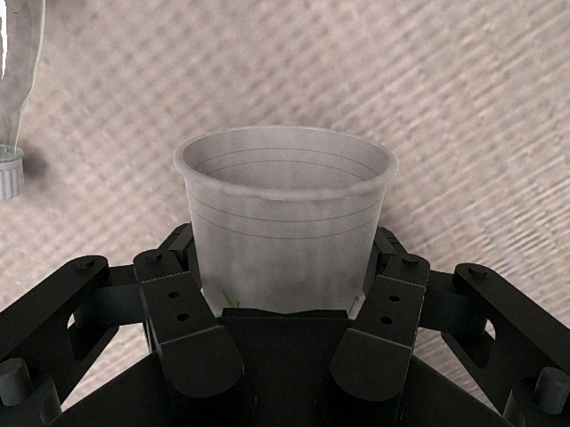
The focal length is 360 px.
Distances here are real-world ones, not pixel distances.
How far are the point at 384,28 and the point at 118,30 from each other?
14.2 centimetres

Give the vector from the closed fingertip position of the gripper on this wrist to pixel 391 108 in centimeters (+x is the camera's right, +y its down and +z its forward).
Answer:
(6.1, -7.0, 5.0)

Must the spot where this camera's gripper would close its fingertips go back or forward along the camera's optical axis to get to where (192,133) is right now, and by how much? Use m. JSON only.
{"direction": "forward", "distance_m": 0.055}

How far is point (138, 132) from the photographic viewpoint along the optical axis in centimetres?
20.8

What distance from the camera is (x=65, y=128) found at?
207 mm

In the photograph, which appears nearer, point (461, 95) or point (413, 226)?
point (461, 95)

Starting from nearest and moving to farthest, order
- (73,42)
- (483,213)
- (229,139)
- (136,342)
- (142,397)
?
(142,397)
(229,139)
(73,42)
(483,213)
(136,342)

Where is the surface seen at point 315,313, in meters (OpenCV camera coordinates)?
(0.008, 0.025, 0.088)

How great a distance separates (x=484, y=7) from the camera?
18.6cm

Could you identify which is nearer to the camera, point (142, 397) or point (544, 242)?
point (142, 397)

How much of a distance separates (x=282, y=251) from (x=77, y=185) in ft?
0.60

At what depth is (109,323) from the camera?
0.11m

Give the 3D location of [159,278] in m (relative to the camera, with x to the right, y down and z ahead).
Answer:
(-0.031, 0.016, 0.088)

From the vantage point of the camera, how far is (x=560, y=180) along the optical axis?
21.8cm

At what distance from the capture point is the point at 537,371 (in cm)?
7.6

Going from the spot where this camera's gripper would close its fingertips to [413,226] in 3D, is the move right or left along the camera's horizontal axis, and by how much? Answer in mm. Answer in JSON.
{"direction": "right", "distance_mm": 84}

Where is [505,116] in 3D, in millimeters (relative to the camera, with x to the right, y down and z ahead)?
(127, -56, 205)

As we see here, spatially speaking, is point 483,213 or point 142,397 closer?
point 142,397

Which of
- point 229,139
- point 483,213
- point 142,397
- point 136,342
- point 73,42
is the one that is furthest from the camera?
point 136,342

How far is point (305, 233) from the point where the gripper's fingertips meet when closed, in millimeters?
66

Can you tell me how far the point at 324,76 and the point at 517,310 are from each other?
153 millimetres

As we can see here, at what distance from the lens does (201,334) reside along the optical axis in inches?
2.63

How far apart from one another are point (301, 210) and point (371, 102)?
0.463ft

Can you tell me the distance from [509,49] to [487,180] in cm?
7.3

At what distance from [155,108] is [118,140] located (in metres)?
0.03

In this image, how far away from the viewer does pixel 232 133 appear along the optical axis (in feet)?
0.43

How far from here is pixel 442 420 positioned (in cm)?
6.0
